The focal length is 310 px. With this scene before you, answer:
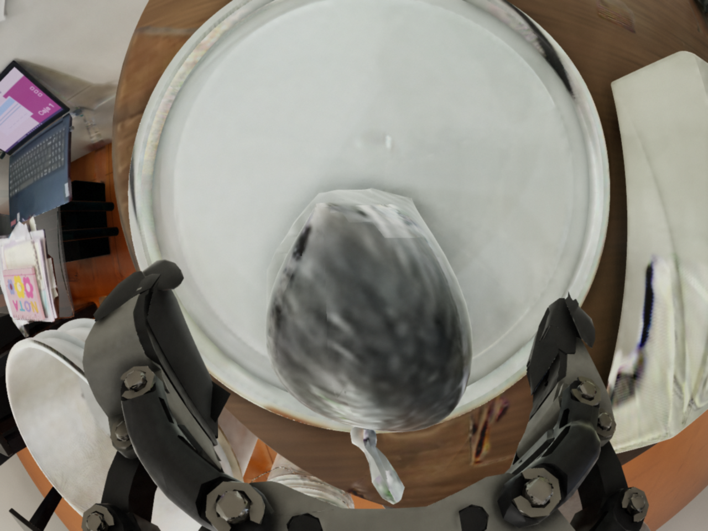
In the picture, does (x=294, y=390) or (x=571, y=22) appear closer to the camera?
(x=294, y=390)

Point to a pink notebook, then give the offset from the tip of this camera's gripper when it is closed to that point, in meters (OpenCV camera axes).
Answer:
(26, 291), offset (-0.854, 0.058, 0.369)

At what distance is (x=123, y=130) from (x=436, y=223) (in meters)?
0.22

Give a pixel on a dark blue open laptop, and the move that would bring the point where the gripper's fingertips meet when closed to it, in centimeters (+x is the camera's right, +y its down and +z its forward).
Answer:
(46,174), offset (-79.6, -24.4, 37.9)

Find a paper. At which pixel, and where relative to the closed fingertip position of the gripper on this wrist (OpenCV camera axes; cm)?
(18, 254), offset (-90.0, -4.1, 36.6)

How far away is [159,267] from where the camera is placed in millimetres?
74

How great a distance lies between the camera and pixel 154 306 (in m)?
0.06

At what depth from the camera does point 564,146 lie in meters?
0.16

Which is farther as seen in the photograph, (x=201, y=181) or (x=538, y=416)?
(x=201, y=181)

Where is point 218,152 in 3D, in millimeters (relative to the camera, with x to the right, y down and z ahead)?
(-77, -64, 158)

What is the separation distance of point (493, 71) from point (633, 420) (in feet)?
0.85

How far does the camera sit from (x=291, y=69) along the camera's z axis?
15.4 centimetres

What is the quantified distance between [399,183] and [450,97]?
6.1 centimetres

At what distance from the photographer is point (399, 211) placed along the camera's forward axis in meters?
0.11

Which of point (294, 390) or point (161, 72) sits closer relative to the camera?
point (294, 390)

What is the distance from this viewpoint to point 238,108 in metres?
0.15

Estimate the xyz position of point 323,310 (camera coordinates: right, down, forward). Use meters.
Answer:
(-0.008, 0.013, 0.086)

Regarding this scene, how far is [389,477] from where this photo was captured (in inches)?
3.97

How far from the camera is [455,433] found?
0.19 m

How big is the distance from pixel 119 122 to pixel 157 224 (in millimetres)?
91
